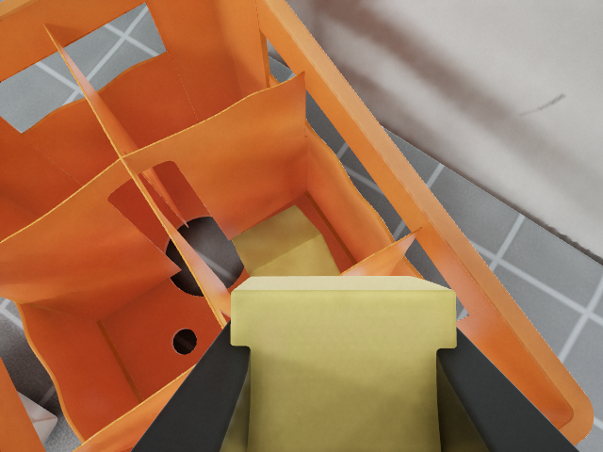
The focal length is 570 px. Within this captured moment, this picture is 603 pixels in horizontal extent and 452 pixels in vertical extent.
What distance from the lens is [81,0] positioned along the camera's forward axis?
0.19 metres

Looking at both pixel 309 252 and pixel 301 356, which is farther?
pixel 309 252

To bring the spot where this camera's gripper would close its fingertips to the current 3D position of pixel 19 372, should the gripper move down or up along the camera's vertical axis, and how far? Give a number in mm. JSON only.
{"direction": "down", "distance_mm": 51}

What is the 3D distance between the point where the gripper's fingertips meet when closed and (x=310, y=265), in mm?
138

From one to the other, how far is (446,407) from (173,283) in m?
0.21

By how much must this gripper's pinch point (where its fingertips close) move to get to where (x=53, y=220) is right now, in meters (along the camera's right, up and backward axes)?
(-0.080, 0.021, -0.074)

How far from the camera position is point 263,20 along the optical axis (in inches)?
7.59

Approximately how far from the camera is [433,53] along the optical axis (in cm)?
23.2

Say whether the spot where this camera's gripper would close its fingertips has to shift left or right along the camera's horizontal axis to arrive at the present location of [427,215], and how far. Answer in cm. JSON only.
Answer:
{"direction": "right", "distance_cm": 3.0}

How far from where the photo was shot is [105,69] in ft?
1.05

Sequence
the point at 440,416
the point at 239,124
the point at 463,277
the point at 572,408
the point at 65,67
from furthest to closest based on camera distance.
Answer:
the point at 65,67 → the point at 239,124 → the point at 463,277 → the point at 572,408 → the point at 440,416

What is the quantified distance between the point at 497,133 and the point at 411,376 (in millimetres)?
191

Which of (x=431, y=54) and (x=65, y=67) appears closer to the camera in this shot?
(x=431, y=54)

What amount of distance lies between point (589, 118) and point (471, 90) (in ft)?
0.16

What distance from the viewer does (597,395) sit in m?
0.26

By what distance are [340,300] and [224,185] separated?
0.14 m

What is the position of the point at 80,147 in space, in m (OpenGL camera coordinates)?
(-0.100, 0.036, -0.257)

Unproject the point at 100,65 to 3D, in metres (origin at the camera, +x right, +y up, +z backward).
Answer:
(-0.114, 0.091, -0.321)

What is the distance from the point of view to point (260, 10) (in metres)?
0.19

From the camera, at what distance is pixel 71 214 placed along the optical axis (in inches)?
6.90

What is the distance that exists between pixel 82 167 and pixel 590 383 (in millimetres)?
259

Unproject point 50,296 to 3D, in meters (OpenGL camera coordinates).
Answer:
(-0.097, -0.027, -0.218)

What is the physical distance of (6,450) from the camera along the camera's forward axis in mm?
148

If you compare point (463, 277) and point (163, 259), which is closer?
point (463, 277)

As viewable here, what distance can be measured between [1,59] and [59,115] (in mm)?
41

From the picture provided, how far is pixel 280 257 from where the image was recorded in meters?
0.23

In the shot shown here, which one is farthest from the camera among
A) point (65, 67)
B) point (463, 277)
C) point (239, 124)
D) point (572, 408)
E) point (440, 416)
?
point (65, 67)
